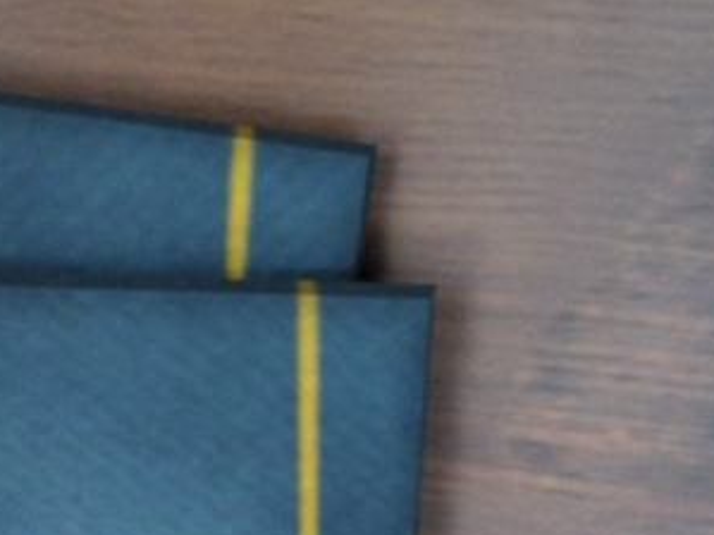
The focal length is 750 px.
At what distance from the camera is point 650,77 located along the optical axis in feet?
0.331

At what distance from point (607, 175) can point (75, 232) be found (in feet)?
0.224

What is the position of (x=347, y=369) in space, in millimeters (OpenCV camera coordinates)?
(-2, 14, 97)

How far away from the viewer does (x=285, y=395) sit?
0.097m

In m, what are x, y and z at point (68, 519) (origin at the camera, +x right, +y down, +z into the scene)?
(-0.041, 0.036, 0.099)

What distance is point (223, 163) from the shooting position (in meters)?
0.091

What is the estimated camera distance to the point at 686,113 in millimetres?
103

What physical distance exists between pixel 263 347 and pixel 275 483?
0.069 feet

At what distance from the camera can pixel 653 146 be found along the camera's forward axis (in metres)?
0.104

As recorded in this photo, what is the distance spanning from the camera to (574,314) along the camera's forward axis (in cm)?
11.0

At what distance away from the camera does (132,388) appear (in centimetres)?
9.4

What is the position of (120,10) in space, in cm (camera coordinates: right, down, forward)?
(-2.9, -3.0, 9.0)

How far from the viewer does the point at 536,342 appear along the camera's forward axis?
11.0 centimetres

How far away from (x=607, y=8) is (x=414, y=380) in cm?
5.0

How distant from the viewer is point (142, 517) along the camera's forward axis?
0.329ft
